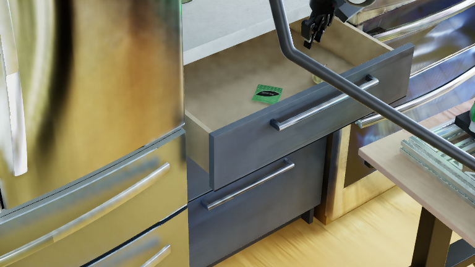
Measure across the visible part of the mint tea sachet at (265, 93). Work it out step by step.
True size ~ 6.8 cm
Opposite edges: (255, 91), (280, 96)
Size in pixels = sqrt((280 - 255)**2 + (96 - 91)**2) = 25 px
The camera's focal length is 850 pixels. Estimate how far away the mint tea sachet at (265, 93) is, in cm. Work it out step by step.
Depth = focal length * true size / size in pixels = 850 * 6.8 / 25 = 231.2 cm
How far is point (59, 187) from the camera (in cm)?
175.4
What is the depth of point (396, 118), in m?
1.55
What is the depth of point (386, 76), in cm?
221.2
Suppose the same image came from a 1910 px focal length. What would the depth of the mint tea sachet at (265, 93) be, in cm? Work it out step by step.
Depth = focal length * true size / size in pixels = 1910 * 6.8 / 25 = 519.5 cm
